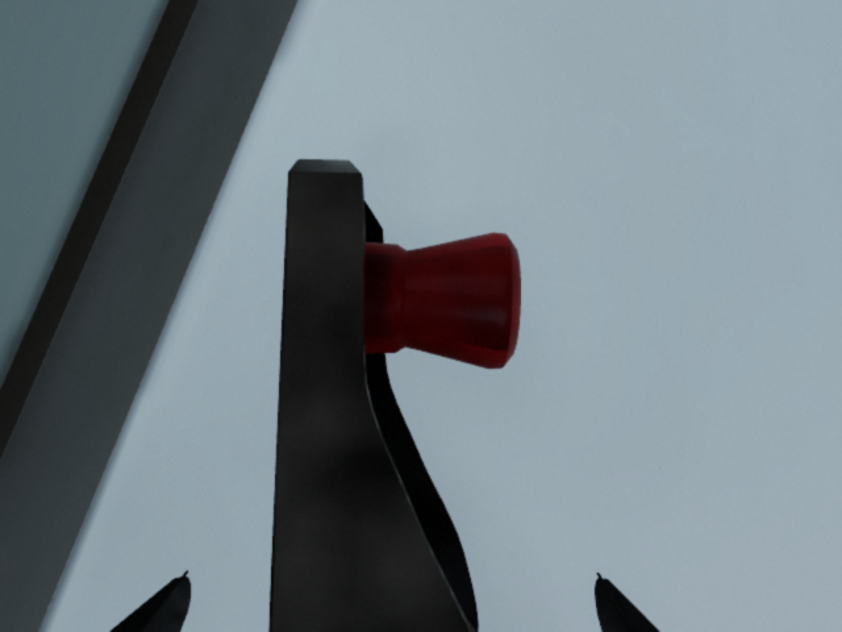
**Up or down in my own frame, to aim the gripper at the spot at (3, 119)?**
up

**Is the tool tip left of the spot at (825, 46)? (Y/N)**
Y

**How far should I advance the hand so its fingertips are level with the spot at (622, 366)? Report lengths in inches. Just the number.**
1.5

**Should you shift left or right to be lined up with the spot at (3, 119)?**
left

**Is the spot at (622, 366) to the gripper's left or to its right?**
right

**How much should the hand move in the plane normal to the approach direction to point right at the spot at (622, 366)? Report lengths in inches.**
right 2.2; up 1.1

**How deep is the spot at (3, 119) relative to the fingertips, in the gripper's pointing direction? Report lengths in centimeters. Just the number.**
5.6

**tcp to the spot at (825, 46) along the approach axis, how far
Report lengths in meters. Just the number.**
0.063

